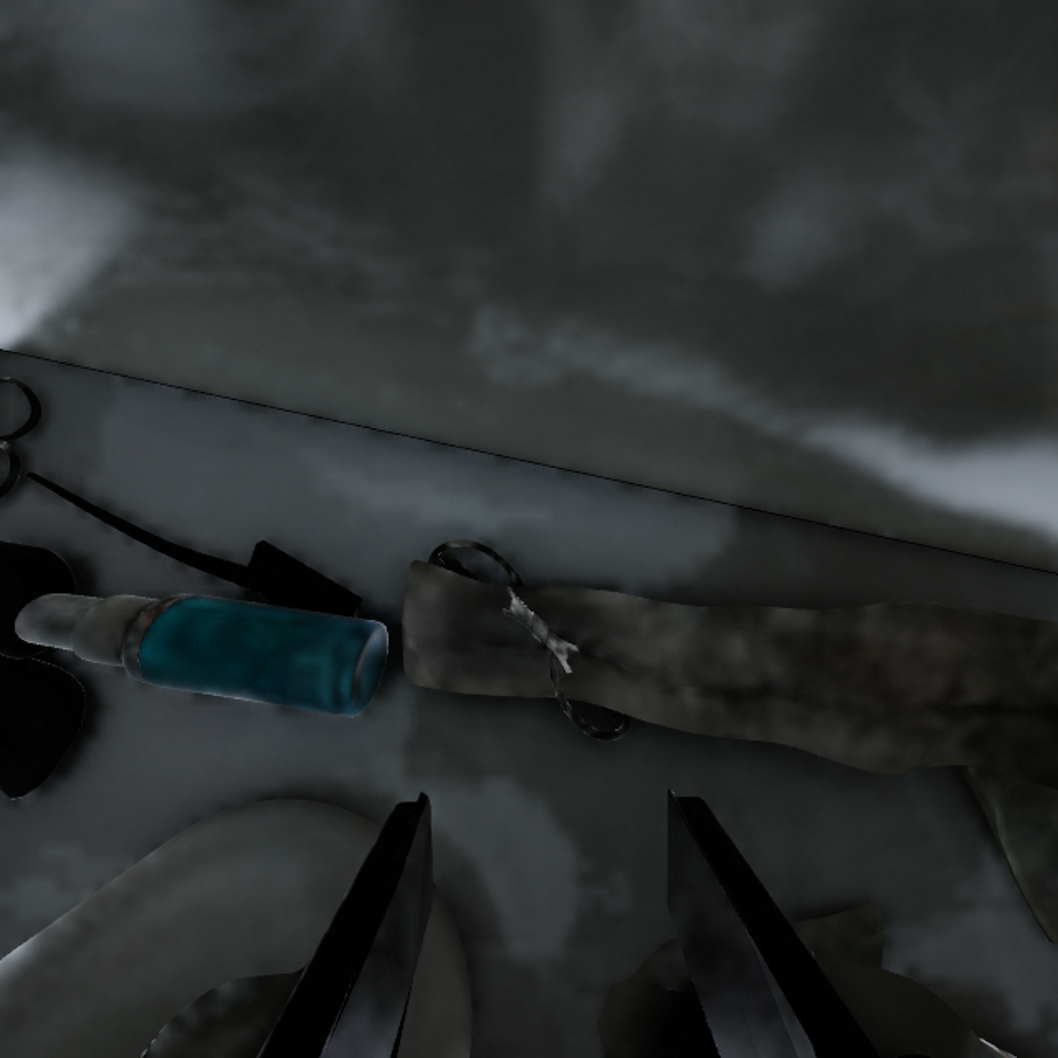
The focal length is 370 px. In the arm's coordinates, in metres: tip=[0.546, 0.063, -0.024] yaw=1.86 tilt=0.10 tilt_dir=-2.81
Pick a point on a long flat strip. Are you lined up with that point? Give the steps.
Long flat strip: at (794, 667)
Where the gripper would land: (541, 735)
Offset right in the image ≈ 0.072 m
Offset up in the image ≈ 0.027 m
Image right, in the arm's axes = (cos(yaw), sin(yaw)) = (cos(1.86), sin(1.86)) = (-0.285, 0.958)
Image up, in the arm's axes = (-sin(yaw), cos(yaw)) = (-0.958, -0.285)
Move = offset right * image right + offset up * image up = 0.072 * (-0.285, 0.958) + 0.027 * (-0.958, -0.285) = (-0.046, 0.061) m
New position = tip + move = (0.546, 0.063) + (-0.046, 0.061) = (0.500, 0.124) m
Distance to move = sqrt((-0.046)^2 + 0.061^2) = 0.076 m
Lined up (within 0.02 m)? 0.076 >= 0.02, so no
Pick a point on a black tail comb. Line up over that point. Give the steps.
Black tail comb: at (323, 594)
Where the gripper would land: (541, 735)
Offset right in the image ≈ -0.073 m
Offset up in the image ≈ 0.046 m
Image right, in the arm's axes = (cos(yaw), sin(yaw)) = (cos(1.86), sin(1.86)) = (-0.285, 0.958)
Image up, in the arm's axes = (-sin(yaw), cos(yaw)) = (-0.958, -0.285)
Move = offset right * image right + offset up * image up = -0.073 * (-0.285, 0.958) + 0.046 * (-0.958, -0.285) = (-0.023, -0.083) m
New position = tip + move = (0.546, 0.063) + (-0.023, -0.083) = (0.523, -0.020) m
Distance to move = sqrt((-0.023)^2 + (-0.083)^2) = 0.086 m
Lined up before the move (within 0.02 m)? 0.086 >= 0.02, so no
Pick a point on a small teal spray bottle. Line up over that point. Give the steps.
Small teal spray bottle: at (209, 642)
Where the gripper would land: (541, 735)
Offset right in the image ≈ -0.090 m
Offset up in the image ≈ 0.034 m
Image right, in the arm's axes = (cos(yaw), sin(yaw)) = (cos(1.86), sin(1.86)) = (-0.285, 0.958)
Image up, in the arm's axes = (-sin(yaw), cos(yaw)) = (-0.958, -0.285)
Move = offset right * image right + offset up * image up = -0.090 * (-0.285, 0.958) + 0.034 * (-0.958, -0.285) = (-0.007, -0.096) m
New position = tip + move = (0.546, 0.063) + (-0.007, -0.096) = (0.539, -0.033) m
Distance to move = sqrt((-0.007)^2 + (-0.096)^2) = 0.096 m
Lined up before the move (within 0.02 m)? 0.096 >= 0.02, so no
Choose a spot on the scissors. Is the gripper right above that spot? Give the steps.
Scissors: at (9, 486)
Where the gripper would land: (541, 735)
Offset right in the image ≈ -0.188 m
Offset up in the image ≈ 0.083 m
Image right, in the arm's axes = (cos(yaw), sin(yaw)) = (cos(1.86), sin(1.86)) = (-0.285, 0.958)
Image up, in the arm's axes = (-sin(yaw), cos(yaw)) = (-0.958, -0.285)
Move = offset right * image right + offset up * image up = -0.188 * (-0.285, 0.958) + 0.083 * (-0.958, -0.285) = (-0.026, -0.204) m
New position = tip + move = (0.546, 0.063) + (-0.026, -0.204) = (0.520, -0.141) m
Distance to move = sqrt((-0.026)^2 + (-0.204)^2) = 0.206 m
Lined up (within 0.02 m)? 0.206 >= 0.02, so no
